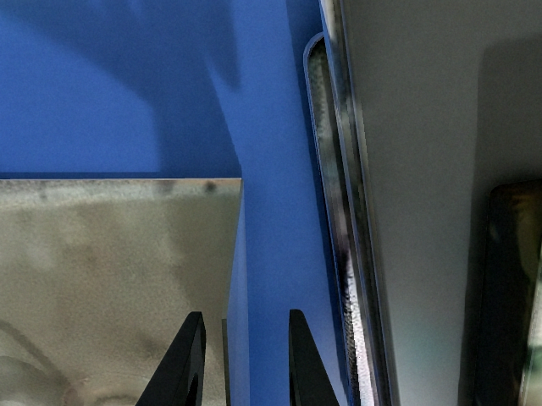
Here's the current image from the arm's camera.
1. Is the surface at (345, 232) within 1 cm of the gripper's line of approach?
no
2. How far are you from the surface at (449, 102)? Measure from the fingertips.
The surface at (449, 102) is located 7.8 cm from the end effector's fingertips.
3. Measure how far the surface at (358, 13) is from the gripper's fingertips.
Distance from the claw tips to the surface at (358, 13) is estimated at 8.4 cm.
4. what depth is the surface at (345, 232) at
Along the camera's viewing axis, the surface at (345, 232) is 12.9 cm out.
